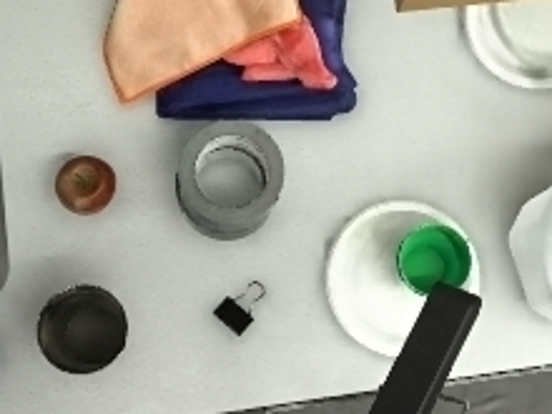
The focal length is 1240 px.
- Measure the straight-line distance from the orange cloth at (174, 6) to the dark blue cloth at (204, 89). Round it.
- ~0.1 m
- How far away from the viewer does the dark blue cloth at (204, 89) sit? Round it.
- ~1.4 m
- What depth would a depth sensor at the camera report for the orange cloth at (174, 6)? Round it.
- ~1.4 m
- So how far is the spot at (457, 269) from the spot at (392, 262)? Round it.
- ~0.1 m
